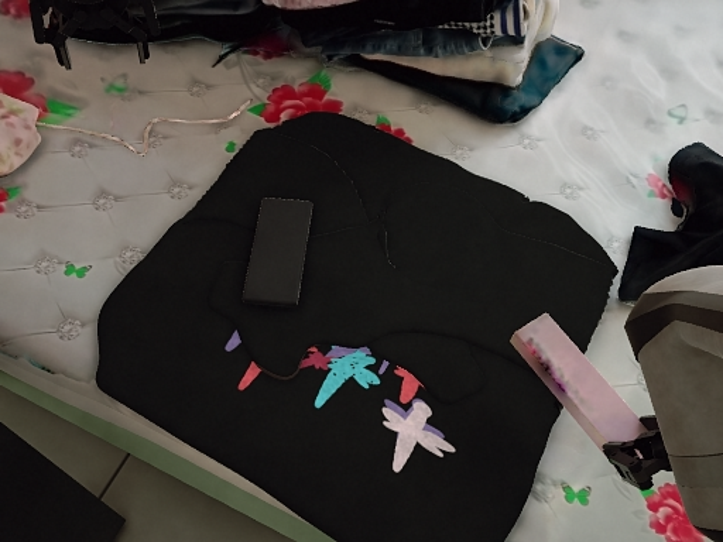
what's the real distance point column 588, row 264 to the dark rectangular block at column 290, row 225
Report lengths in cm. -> Roughly 41 centimeters
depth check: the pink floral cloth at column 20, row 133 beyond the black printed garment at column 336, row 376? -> Yes
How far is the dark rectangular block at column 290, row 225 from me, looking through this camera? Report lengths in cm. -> Roughly 92 centimeters
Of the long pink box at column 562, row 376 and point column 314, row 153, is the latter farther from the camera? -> Yes
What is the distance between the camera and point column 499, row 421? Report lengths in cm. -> Roughly 80 centimeters
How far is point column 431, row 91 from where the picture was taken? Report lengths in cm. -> Roughly 111 centimeters
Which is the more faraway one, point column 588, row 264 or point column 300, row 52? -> Point column 300, row 52
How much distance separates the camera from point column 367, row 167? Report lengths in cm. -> Roughly 100 centimeters
